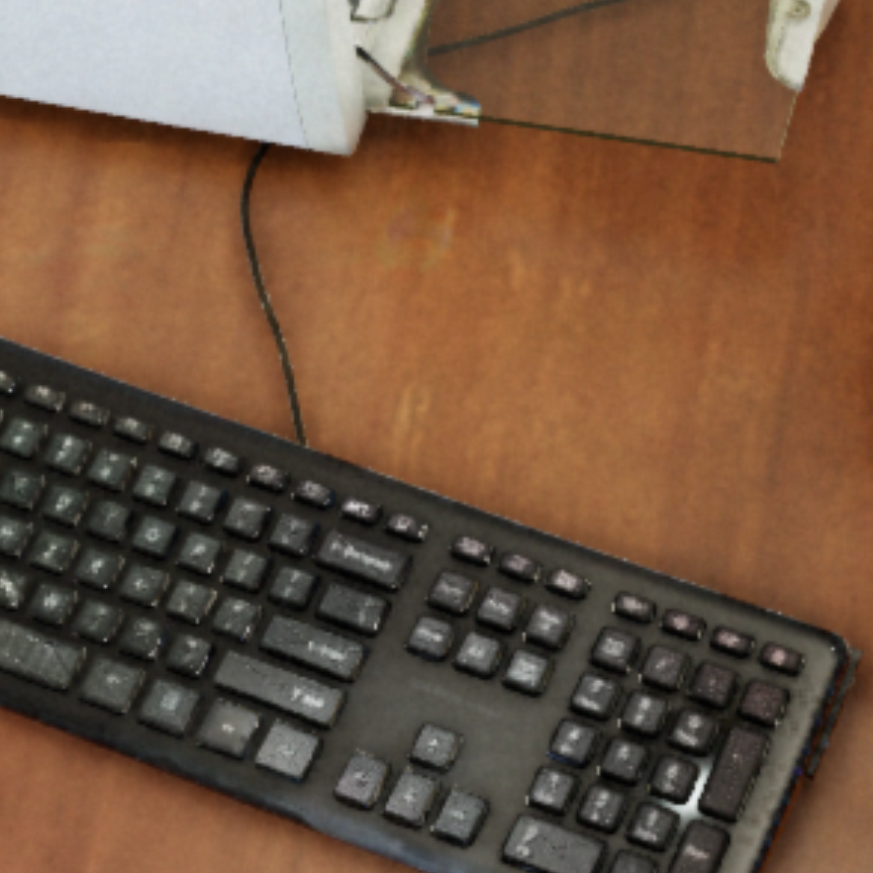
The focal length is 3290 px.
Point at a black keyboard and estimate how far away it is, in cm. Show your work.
Position in the image: (200, 583)
Edges: (166, 773), (289, 439)
Size in pixels = √((289 − 166)² + (773 − 439)²) = 356 px
Actual size ≈ 13.6 cm
Depth = focal length × actual size / size in pixels = 3290 × 13.6 / 356 = 125.7 cm
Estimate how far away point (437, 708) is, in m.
1.18
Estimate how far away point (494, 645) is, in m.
1.19
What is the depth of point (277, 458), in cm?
123.4
